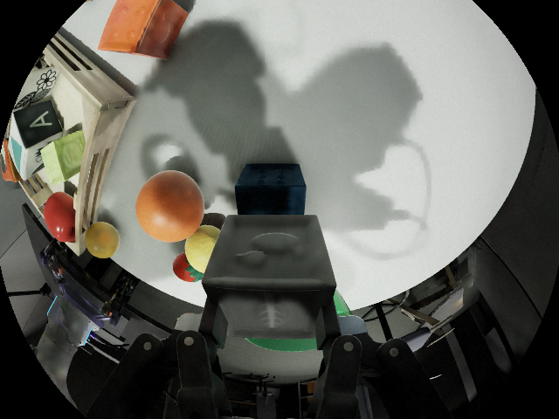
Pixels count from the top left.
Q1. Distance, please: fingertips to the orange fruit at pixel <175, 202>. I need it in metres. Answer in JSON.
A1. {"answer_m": 0.104}

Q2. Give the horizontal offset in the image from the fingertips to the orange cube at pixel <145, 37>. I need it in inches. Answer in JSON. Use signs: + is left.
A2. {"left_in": 4.0}

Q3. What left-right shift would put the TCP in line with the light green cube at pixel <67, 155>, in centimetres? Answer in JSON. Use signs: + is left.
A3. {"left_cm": 25.7}

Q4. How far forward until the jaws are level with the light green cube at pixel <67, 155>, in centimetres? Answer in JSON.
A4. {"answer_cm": 7.8}

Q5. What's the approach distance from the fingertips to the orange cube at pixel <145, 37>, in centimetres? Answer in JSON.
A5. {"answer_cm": 7.4}

